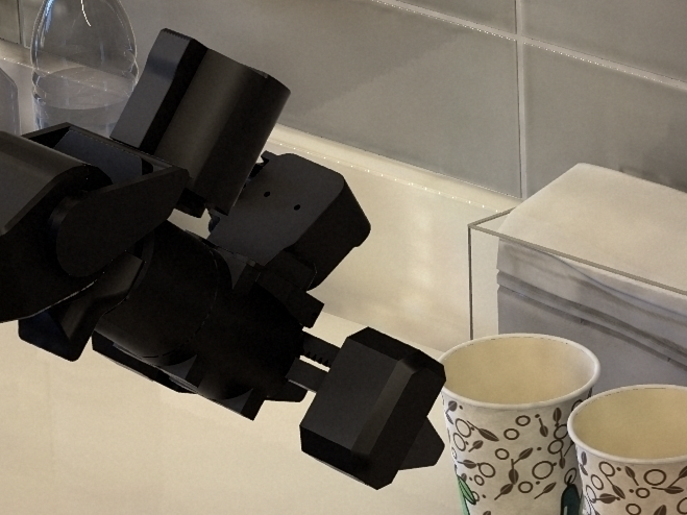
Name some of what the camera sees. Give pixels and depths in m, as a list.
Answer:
- paper cup [670,504]: 2.782 m

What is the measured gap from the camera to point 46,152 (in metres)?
2.247

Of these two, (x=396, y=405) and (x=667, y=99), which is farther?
(x=667, y=99)

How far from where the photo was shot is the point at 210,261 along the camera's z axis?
231.7 cm

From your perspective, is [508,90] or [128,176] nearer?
[128,176]

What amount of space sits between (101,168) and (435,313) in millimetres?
884

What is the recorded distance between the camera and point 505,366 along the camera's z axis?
291.1 centimetres

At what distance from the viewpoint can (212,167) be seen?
2.291 m

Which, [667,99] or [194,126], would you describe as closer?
[194,126]

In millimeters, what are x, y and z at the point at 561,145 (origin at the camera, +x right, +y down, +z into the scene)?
(124, -64, 3057)

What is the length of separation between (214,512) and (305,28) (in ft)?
1.094

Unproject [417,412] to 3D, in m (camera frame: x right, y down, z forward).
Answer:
(0.032, 0.067, 2.324)

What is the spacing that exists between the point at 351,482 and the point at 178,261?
2.386 ft

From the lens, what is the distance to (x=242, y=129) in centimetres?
229.6

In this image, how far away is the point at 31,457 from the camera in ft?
10.018

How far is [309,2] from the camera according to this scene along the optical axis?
3.154 m

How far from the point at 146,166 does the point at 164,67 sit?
4.9 cm

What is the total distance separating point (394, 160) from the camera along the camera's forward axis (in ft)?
10.344
